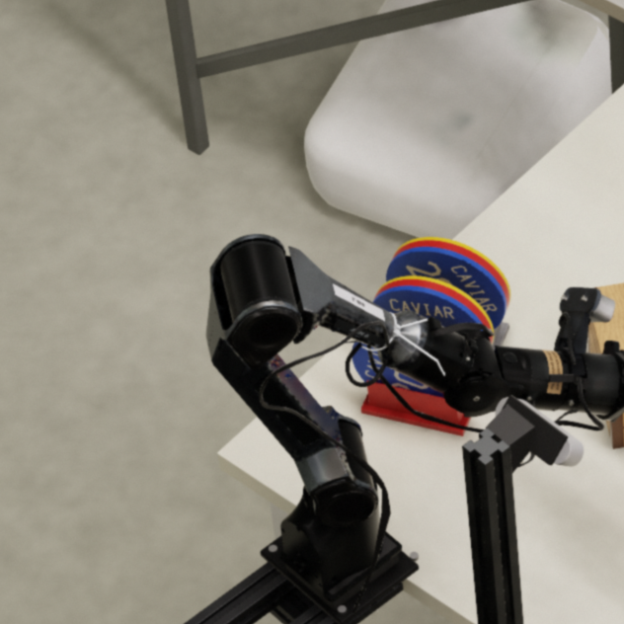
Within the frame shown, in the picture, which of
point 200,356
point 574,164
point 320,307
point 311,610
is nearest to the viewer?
point 320,307

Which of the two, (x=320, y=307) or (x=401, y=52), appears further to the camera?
(x=401, y=52)

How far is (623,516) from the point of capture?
4569 mm

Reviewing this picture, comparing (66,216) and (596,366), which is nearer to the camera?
(596,366)

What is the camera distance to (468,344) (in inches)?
169.34

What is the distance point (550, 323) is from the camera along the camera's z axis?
474.0 centimetres

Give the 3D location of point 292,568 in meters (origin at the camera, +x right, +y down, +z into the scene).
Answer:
(-0.019, 0.250, 4.489)

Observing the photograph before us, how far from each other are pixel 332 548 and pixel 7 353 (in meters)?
1.41

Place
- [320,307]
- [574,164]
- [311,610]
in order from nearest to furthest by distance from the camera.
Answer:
[320,307], [311,610], [574,164]

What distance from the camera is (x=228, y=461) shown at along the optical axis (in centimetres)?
465.7

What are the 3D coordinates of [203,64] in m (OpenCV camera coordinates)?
(-0.136, -0.312, 5.822)

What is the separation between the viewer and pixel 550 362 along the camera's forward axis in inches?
170.73

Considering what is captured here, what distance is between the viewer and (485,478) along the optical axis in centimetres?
397.6

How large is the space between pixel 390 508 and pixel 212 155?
1.42 metres

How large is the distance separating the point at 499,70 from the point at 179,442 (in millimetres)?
631

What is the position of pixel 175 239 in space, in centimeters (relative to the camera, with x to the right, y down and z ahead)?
(-17.4, -9.2, 586.1)

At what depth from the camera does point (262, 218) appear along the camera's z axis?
5872mm

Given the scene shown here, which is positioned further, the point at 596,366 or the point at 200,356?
the point at 200,356

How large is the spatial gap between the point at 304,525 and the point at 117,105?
1691 millimetres

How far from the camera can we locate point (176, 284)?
581.2 cm

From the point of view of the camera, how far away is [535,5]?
585.9 cm

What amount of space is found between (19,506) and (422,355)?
56.29 inches

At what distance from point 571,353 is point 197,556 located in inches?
50.25
